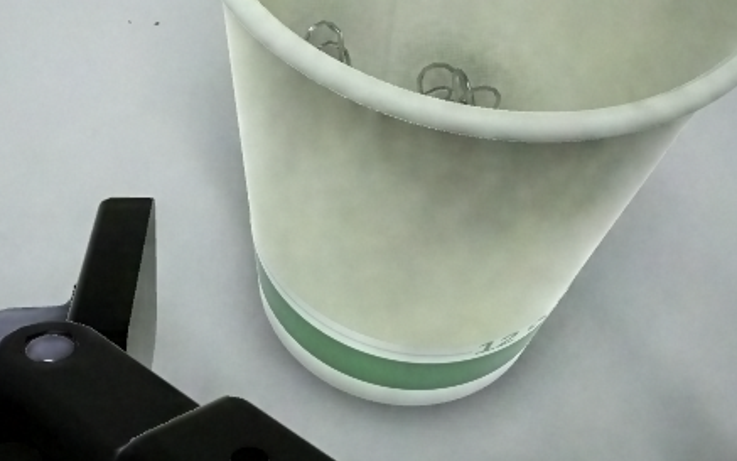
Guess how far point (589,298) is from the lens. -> Approx. 25.4 cm
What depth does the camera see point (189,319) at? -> Approx. 24.0 cm
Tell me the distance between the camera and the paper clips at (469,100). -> Approx. 23.4 cm
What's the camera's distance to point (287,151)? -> Approx. 17.1 cm
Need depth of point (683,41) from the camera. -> Approx. 19.3 cm
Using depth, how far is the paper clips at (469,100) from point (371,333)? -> Approx. 5.6 cm
